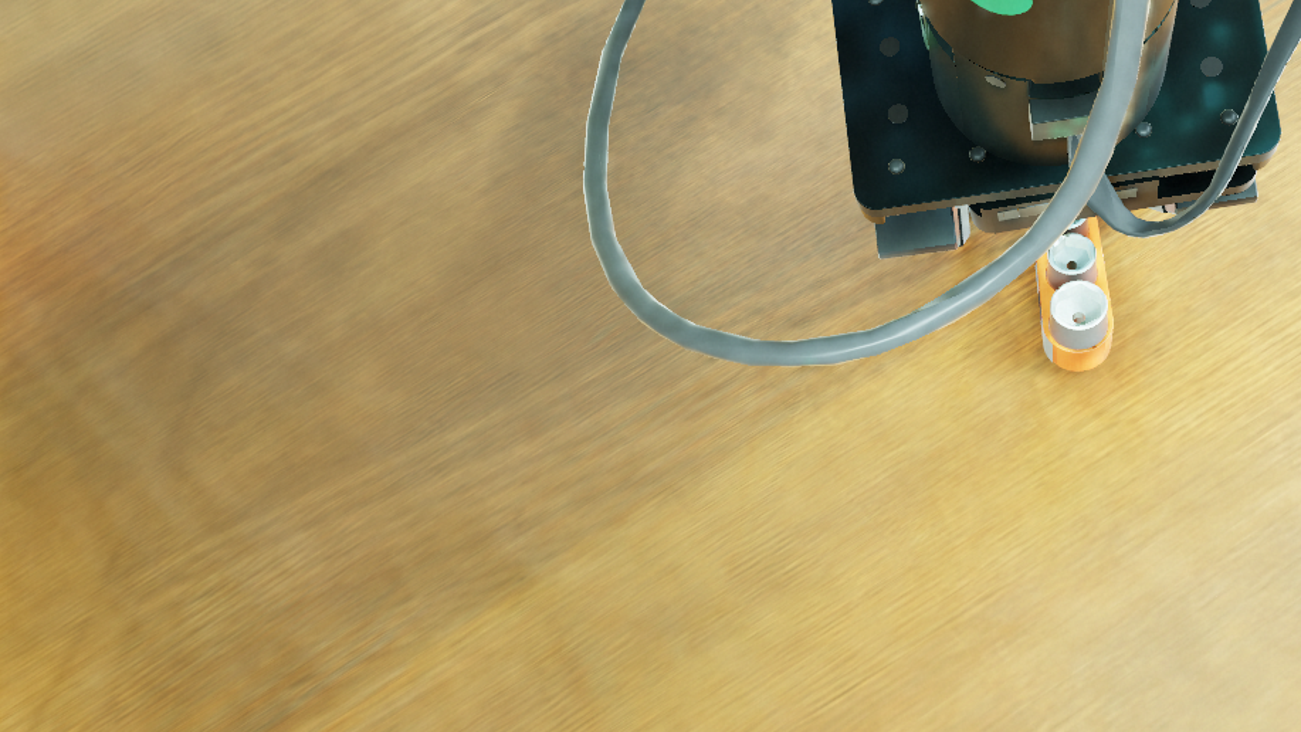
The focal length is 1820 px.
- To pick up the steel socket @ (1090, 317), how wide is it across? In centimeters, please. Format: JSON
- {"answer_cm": 1.6}
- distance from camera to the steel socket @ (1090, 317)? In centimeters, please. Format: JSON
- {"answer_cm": 50.7}
